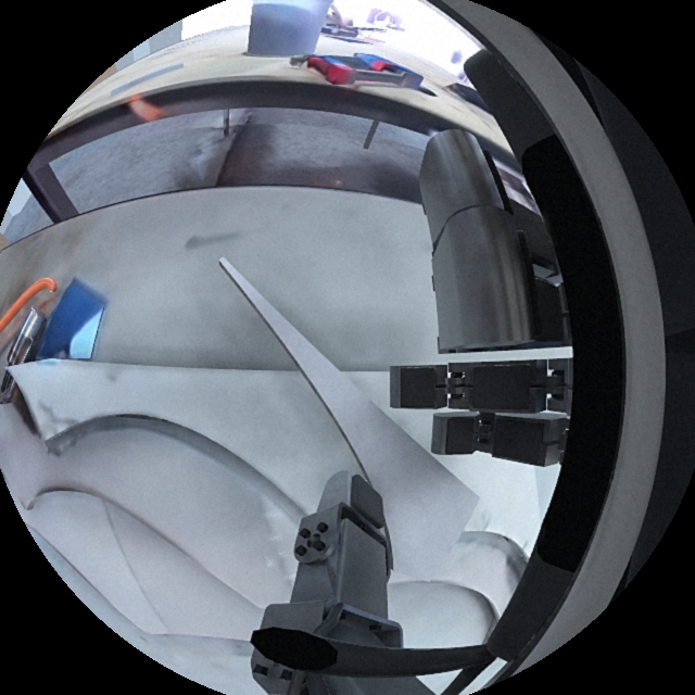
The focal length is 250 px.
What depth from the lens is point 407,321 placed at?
0.713ft

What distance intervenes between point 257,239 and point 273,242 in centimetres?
1.5

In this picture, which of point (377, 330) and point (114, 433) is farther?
point (377, 330)

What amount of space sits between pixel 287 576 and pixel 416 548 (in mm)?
88

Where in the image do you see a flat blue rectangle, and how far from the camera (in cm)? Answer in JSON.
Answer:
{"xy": [70, 315], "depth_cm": 13.0}

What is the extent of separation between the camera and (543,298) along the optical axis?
0.209 ft

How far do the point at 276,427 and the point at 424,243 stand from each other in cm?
23.2

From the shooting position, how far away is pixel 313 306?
0.198 meters

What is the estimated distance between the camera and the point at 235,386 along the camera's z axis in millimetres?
148

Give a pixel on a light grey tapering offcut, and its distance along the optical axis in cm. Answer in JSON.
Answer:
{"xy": [430, 515], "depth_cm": 11.8}

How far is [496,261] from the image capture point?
0.033 meters

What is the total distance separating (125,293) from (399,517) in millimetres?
263

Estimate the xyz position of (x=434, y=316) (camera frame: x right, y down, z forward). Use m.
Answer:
(0.082, -0.029, 0.228)

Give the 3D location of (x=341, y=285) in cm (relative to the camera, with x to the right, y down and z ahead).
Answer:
(-0.5, -5.3, 21.0)

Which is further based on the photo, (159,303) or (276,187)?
(276,187)

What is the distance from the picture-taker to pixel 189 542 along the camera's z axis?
107 mm

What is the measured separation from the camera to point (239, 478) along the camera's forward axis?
132 millimetres

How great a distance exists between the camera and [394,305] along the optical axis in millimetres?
218
